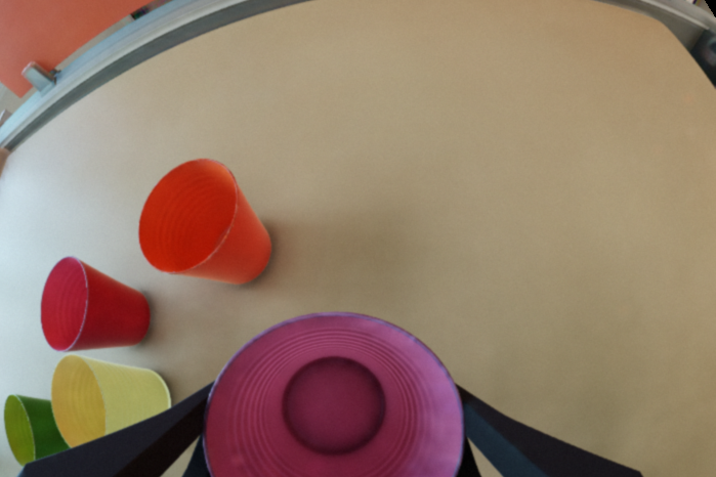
How close are the fingertips to the red plastic cup @ [199, 205], distance-wise? The separation between the fingertips and the red plastic cup @ [199, 205] measures 0.181 m.
